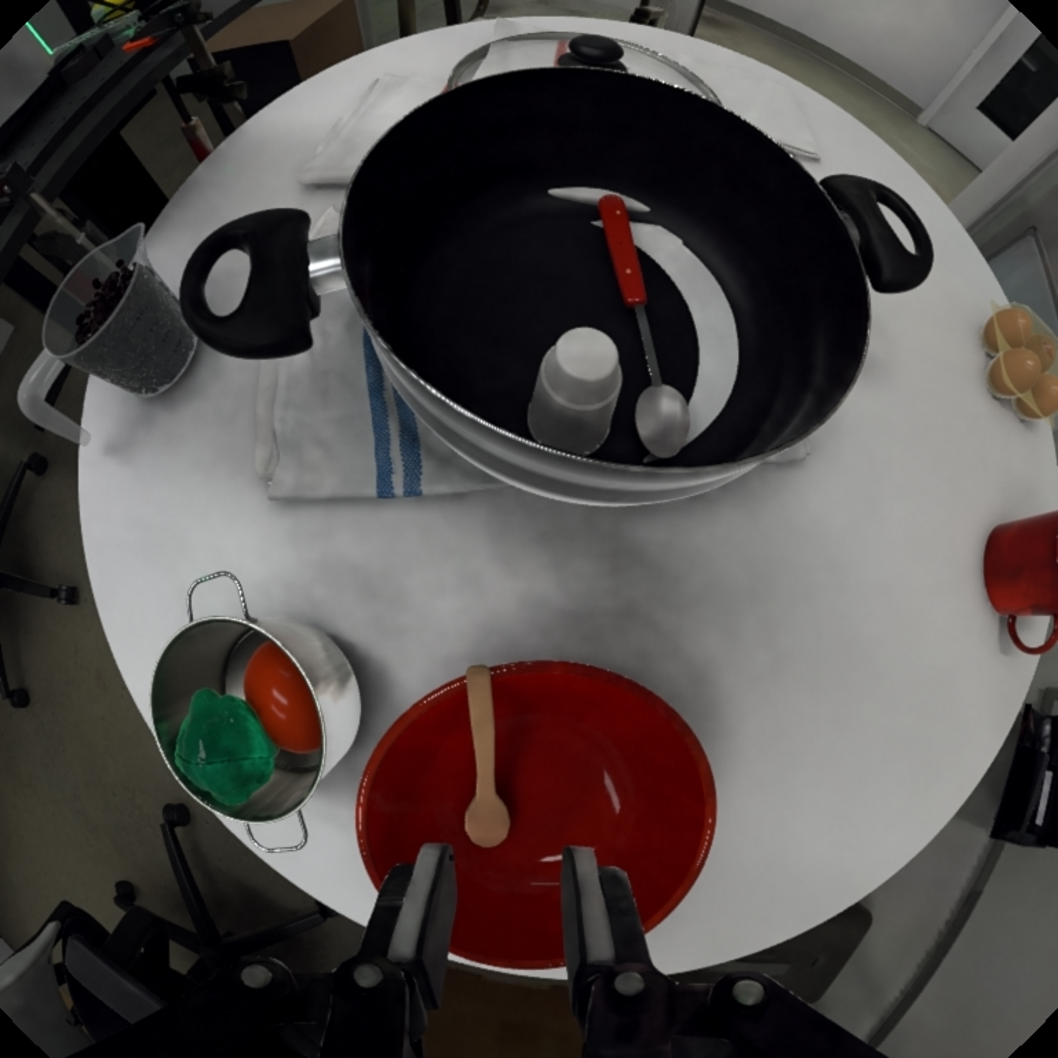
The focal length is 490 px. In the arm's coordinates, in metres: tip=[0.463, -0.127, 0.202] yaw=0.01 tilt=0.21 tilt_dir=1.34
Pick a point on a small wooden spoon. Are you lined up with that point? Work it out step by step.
Small wooden spoon: pixel (485, 805)
Where the gripper would land: (504, 729)
Gap right in the image: about -0.009 m
Gap up in the image: about -0.036 m
Image right, in the arm's axes = (cos(yaw), sin(yaw)) = (cos(0.01), sin(0.01)) = (1.000, 0.010)
Image up, in the arm's axes = (-sin(yaw), cos(yaw)) = (-0.010, 1.000)
Move = gap right * image right + gap up * image up = -0.009 * (1.000, 0.010) + (-0.036) * (-0.010, 1.000) = (-0.009, -0.036) m
Target = tip + move = (0.463, -0.127) + (-0.009, -0.036) = (0.454, -0.163) m
Distance to move = sqrt((-0.009)^2 + (-0.036)^2) = 0.037 m
Lined up (within 0.02 m)? 0.037 >= 0.02, so no
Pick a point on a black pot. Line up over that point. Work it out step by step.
Black pot: pixel (477, 170)
Where the gripper would land: (504, 729)
Gap right in the image: about -0.022 m
Gap up in the image: about 0.321 m
Image right, in the arm's axes = (cos(yaw), sin(yaw)) = (cos(0.01), sin(0.01)) = (1.000, 0.010)
Image up, in the arm's axes = (-sin(yaw), cos(yaw)) = (-0.010, 1.000)
Move = gap right * image right + gap up * image up = -0.022 * (1.000, 0.010) + 0.321 * (-0.010, 1.000) = (-0.025, 0.321) m
Target = tip + move = (0.463, -0.127) + (-0.025, 0.321) = (0.438, 0.194) m
Distance to move = sqrt((-0.025)^2 + 0.321^2) = 0.322 m
Already lined up (within 0.02 m)? 0.322 >= 0.02, so no
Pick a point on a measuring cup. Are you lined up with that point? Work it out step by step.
Measuring cup: pixel (128, 349)
Where the gripper would land: (504, 729)
Gap right in the image: about -0.218 m
Gap up in the image: about 0.197 m
Image right, in the arm's axes = (cos(yaw), sin(yaw)) = (cos(0.01), sin(0.01)) = (1.000, 0.010)
Image up, in the arm's axes = (-sin(yaw), cos(yaw)) = (-0.010, 1.000)
Move = gap right * image right + gap up * image up = -0.218 * (1.000, 0.010) + 0.197 * (-0.010, 1.000) = (-0.220, 0.195) m
Target = tip + move = (0.463, -0.127) + (-0.220, 0.195) = (0.243, 0.068) m
Distance to move = sqrt((-0.220)^2 + 0.195^2) = 0.294 m
Lined up (within 0.02 m)? 0.294 >= 0.02, so no
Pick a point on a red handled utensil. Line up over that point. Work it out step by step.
Red handled utensil: pixel (659, 411)
Where the gripper would land: (504, 729)
Gap right in the image: about 0.084 m
Gap up in the image: about 0.169 m
Image right, in the arm's axes = (cos(yaw), sin(yaw)) = (cos(0.01), sin(0.01)) = (1.000, 0.010)
Image up, in the arm's axes = (-sin(yaw), cos(yaw)) = (-0.010, 1.000)
Move = gap right * image right + gap up * image up = 0.084 * (1.000, 0.010) + 0.169 * (-0.010, 1.000) = (0.082, 0.170) m
Target = tip + move = (0.463, -0.127) + (0.082, 0.170) = (0.545, 0.043) m
Distance to move = sqrt(0.082^2 + 0.170^2) = 0.189 m
Already lined up (within 0.02 m)? 0.189 >= 0.02, so no
